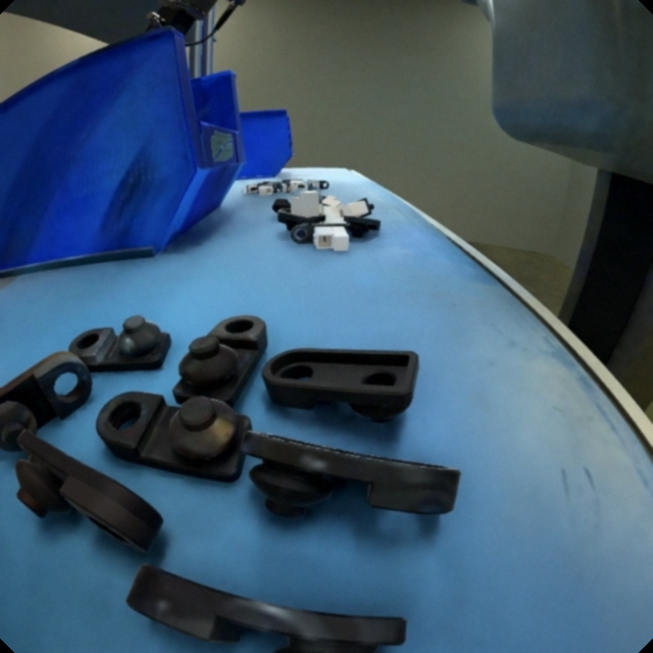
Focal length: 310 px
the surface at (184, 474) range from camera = 69 mm
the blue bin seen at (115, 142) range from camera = 167 mm
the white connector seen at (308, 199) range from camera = 214 mm
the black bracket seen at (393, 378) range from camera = 86 mm
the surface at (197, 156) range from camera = 187 mm
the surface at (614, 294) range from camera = 261 mm
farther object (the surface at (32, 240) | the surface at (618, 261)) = The surface at (618, 261)
